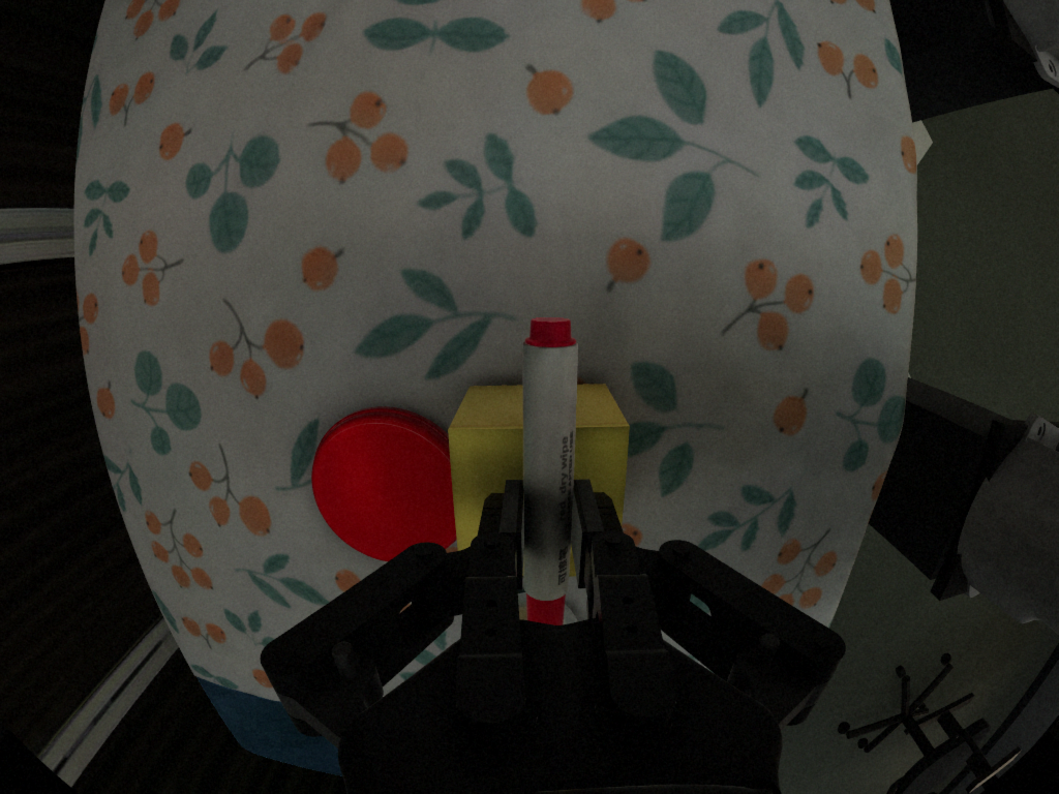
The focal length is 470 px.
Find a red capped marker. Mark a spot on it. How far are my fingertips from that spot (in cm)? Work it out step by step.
Where the fingertips would meet: at (547, 511), depth ≈ 16.4 cm
Red capped marker: at (545, 561), depth ≈ 15.9 cm
Ahead = object depth - fingertip depth = 15.9 - 16.4 = -0.5 cm
Right of the fingertips ≈ -0.1 cm
Down from the fingertips ≈ 1.7 cm
Distance = √(ahead² + right² + down²) = √((-0.5)² + (-0.1)² + 1.7²) = 1.8 cm
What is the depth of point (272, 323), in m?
0.235
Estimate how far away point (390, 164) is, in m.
0.213
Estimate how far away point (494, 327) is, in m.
0.237
